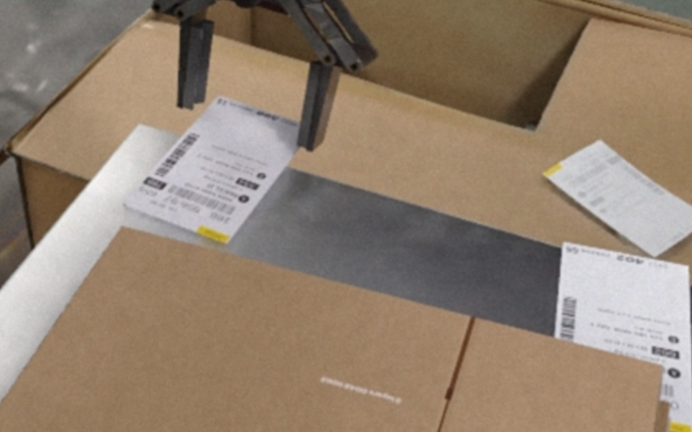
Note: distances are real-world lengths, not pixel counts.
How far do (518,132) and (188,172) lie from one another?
1.561ft

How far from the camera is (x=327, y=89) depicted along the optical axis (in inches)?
29.10

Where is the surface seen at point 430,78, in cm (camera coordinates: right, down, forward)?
(10.8, -17.5, 144.8)

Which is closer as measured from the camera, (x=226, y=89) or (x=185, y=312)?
(x=185, y=312)

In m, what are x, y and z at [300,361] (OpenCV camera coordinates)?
(-0.023, 0.073, 0.568)

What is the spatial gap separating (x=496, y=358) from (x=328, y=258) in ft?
0.530

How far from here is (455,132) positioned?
1.119 m

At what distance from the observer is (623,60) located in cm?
123.1

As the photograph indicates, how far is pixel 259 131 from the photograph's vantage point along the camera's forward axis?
78.7 centimetres

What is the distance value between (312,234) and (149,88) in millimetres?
461

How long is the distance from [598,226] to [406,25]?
47.0 centimetres

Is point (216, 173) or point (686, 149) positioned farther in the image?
point (686, 149)

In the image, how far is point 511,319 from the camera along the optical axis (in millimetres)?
680

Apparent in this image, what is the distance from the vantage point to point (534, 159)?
110.4cm

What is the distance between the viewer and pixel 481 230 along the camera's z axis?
2.410 ft

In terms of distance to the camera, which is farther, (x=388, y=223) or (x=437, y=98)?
(x=437, y=98)

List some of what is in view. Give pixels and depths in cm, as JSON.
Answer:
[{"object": "white shipping label", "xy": [247, 155], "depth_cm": 76.6}]

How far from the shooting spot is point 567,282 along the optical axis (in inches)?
27.61
